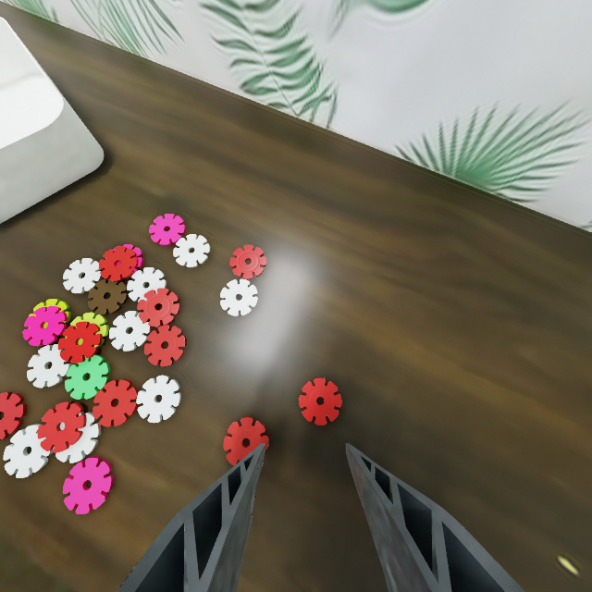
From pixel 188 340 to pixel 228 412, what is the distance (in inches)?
2.51

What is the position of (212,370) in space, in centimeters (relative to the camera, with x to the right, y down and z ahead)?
(-6.6, 5.9, 14.3)

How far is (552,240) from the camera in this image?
168mm

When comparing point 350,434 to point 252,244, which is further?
point 252,244

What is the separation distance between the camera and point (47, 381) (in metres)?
0.140

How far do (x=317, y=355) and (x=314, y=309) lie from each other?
0.037m

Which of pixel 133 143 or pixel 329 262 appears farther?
pixel 133 143

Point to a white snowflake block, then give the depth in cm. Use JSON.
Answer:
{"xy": [154, 283], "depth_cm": 15.5}

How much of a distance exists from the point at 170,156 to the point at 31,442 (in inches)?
10.36

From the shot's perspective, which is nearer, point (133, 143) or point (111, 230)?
point (111, 230)

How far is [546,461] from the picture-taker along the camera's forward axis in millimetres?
130

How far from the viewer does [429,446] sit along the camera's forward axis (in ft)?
0.432

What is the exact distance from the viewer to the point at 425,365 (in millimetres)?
144

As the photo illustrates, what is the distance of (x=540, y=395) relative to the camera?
13.9 centimetres

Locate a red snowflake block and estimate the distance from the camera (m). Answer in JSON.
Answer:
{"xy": [326, 393], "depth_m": 0.137}

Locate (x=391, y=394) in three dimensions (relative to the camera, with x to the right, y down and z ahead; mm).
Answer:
(74, 76, 139)

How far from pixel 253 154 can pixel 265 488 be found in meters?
0.289

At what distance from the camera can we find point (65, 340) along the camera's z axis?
142 millimetres

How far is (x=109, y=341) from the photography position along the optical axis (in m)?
0.147
